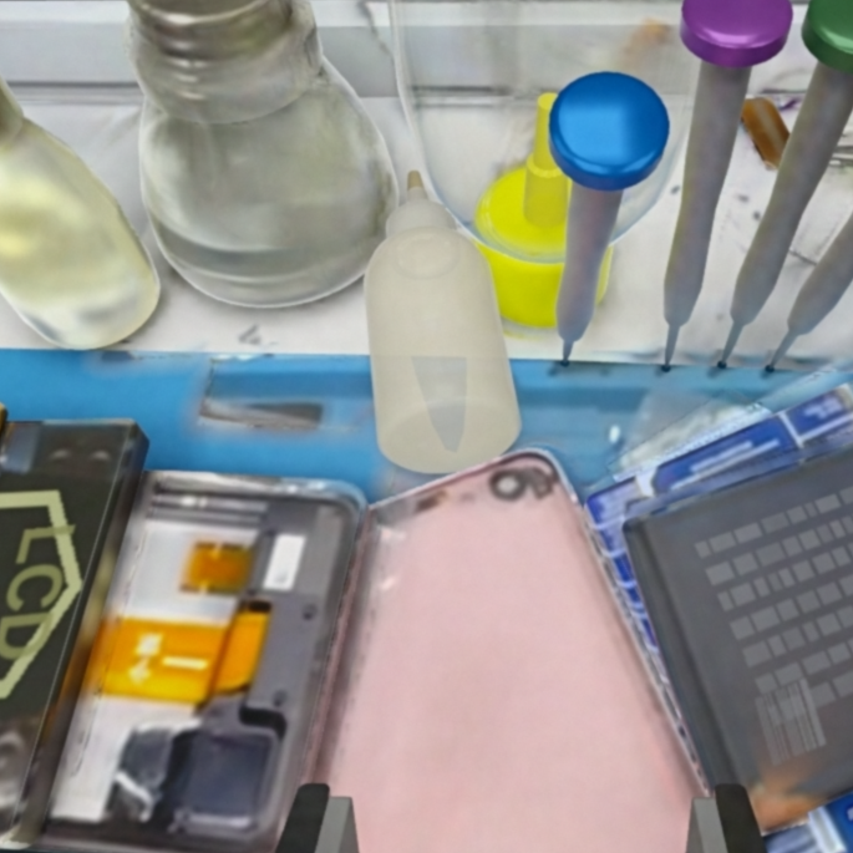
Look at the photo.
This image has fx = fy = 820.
State whether the black battery at (775, 589) appears left or right of the gripper.
A. left B. right
B

Are you pointing at the spot at (681, 732) closely enough that the miss is under 2.3 cm?
A. No B. Yes
A

Robot, is the glass pump bottle at (305, 211) under 26 cm from your finger tips?
A. No B. Yes
B

How should the jaws travel relative to themselves to get to the white squeeze bottle at (461, 336)?
A. 1.6 cm left, 3.2 cm up, 11.2 cm forward B. 1.6 cm left, 3.2 cm down, 11.2 cm forward
A

